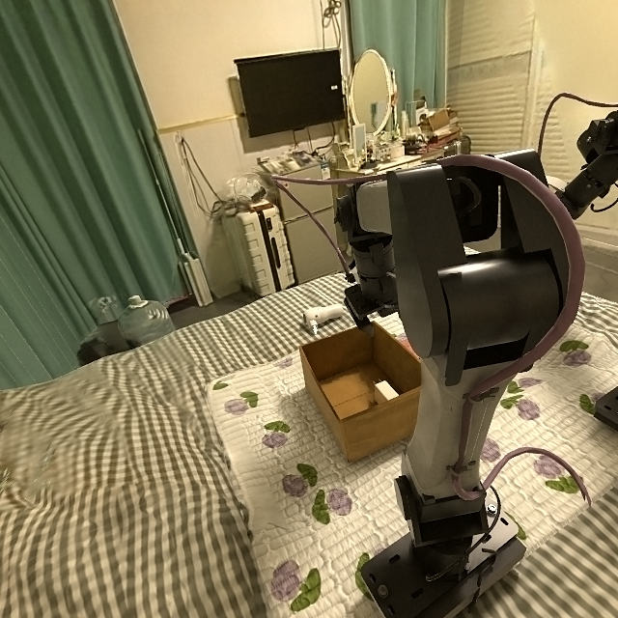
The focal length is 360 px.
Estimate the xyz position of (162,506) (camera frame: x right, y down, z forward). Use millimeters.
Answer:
(-218, 294, 535)

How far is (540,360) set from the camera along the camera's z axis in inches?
30.33

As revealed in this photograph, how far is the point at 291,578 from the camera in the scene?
478 millimetres

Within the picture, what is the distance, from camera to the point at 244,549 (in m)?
0.495

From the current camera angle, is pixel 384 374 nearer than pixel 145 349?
Yes

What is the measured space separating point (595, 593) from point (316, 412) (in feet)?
1.536

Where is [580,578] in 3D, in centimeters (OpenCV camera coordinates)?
(33.3, 33.1, 44.1)

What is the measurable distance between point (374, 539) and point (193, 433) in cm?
38.0

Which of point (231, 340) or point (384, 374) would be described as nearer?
point (384, 374)

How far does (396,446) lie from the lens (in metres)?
0.648

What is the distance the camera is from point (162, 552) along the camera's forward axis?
19.10 inches

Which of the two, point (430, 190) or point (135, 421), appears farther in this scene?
point (135, 421)

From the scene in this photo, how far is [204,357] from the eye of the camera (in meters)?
0.892

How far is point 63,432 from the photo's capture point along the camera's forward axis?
71.8 cm

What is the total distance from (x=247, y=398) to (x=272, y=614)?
387 mm

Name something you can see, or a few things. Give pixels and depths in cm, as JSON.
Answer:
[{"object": "white handheld appliance", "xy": [335, 309], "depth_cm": 95.0}]

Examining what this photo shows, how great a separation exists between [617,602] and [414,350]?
455mm

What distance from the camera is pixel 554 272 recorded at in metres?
0.215
